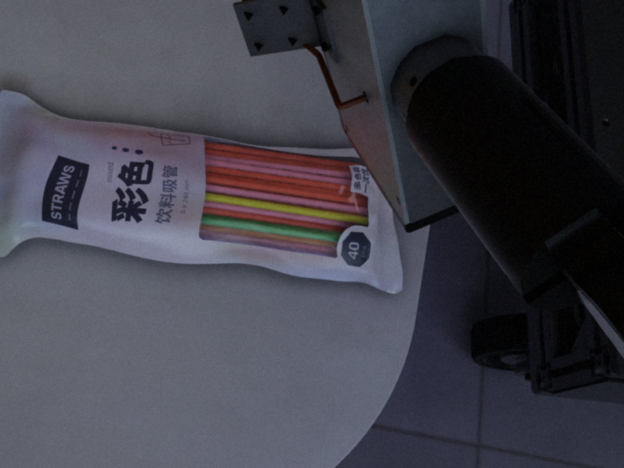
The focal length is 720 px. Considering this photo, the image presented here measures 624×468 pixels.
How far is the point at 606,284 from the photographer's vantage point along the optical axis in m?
0.171

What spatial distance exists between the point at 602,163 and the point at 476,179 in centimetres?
3.4

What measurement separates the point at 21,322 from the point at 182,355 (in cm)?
10.8

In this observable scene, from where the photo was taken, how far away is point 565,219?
0.187 metres

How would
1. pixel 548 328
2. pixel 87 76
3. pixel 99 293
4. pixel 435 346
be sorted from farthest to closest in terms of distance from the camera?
pixel 435 346, pixel 548 328, pixel 87 76, pixel 99 293

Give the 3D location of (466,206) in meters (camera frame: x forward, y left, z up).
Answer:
(0.219, -0.047, 0.008)

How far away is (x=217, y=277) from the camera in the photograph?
519 millimetres

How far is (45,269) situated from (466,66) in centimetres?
35.3

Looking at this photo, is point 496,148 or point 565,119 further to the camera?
point 565,119

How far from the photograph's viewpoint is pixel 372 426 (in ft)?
3.085

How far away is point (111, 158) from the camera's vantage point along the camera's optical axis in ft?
1.596

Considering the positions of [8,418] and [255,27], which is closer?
[255,27]

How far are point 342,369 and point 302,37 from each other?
0.274 meters

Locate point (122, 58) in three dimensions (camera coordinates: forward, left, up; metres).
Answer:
(0.559, 0.148, 0.137)

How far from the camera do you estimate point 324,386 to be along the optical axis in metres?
0.513

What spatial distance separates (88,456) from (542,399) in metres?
0.738

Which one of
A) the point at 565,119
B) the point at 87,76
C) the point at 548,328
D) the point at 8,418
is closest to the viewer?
the point at 8,418

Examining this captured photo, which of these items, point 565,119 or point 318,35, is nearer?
point 318,35

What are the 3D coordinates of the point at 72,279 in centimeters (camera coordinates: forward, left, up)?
(49.1, 16.5, -3.1)

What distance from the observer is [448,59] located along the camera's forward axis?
245 mm

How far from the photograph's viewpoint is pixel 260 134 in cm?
56.8

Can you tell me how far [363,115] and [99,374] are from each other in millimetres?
274

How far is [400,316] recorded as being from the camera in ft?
1.795
